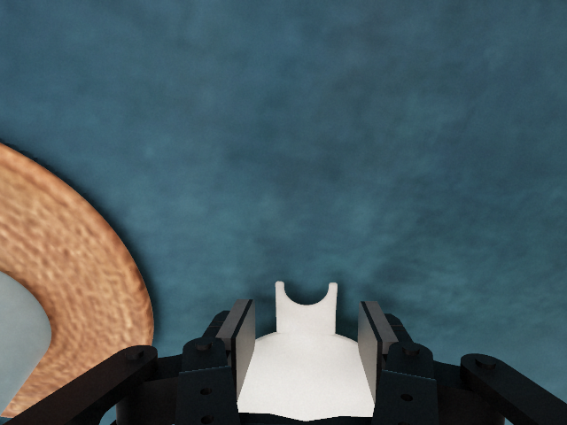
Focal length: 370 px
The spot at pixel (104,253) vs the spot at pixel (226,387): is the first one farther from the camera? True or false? true
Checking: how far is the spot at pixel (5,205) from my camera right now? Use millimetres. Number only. 138
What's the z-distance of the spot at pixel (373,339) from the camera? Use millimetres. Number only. 119
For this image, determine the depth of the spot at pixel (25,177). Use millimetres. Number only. 132
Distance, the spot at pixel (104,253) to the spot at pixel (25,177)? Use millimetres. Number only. 38
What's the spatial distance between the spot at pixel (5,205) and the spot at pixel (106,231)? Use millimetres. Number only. 37
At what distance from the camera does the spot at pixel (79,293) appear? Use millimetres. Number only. 154
